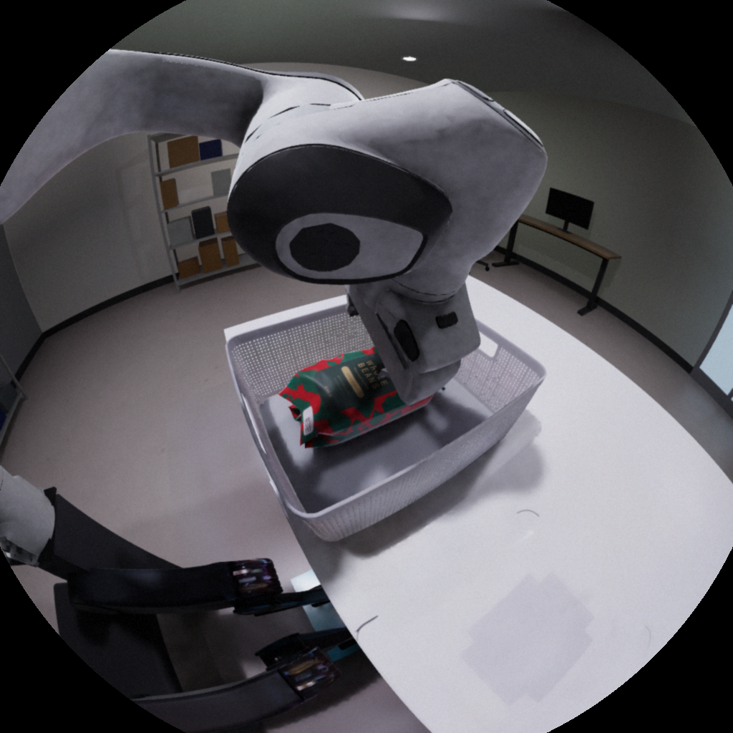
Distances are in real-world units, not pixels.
- Say how far the spot at pixel 318,633 is from the spot at pixel 384,97.
- approximately 30.4 inches
- How far is the spot at pixel 510,456 from me, looking through this camera?
- approximately 14.1 inches
- From where this photo was taken, how far away is the spot at pixel 198,411?
- approximately 53.6 inches
- is the spot at pixel 384,97 more distant from the lens than the spot at pixel 554,454
(Y/N)
- N
- From the camera's point of view, is the spot at pixel 301,562 or the spot at pixel 503,220 farther away?
- the spot at pixel 301,562
- From where this photo was taken, how far away is the spot at pixel 318,633?
- approximately 15.9 inches
- In three-dimensional space, how far apart are the spot at pixel 301,562 and the spot at pixel 198,411?
- approximately 38.9 inches
- What's the straight distance from the spot at pixel 503,220 over to the spot at pixel 554,454?
- approximately 14.9 inches
